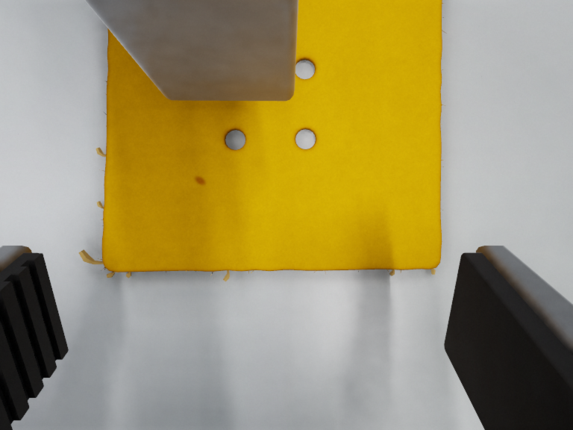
- Distance of point (355, 338) from the gripper fingertips?
- 54 mm in a straight line.
- How much do the fingers need to go left or right to get in line with point (72, 311)?
- Around 57 mm to the left.
- Where's point (541, 41) relative to the claw, left or right?
- Point (541, 41)? right.
- For the tool to point directly at point (72, 311), does it move up or down in the camera picture?
- Shift down.
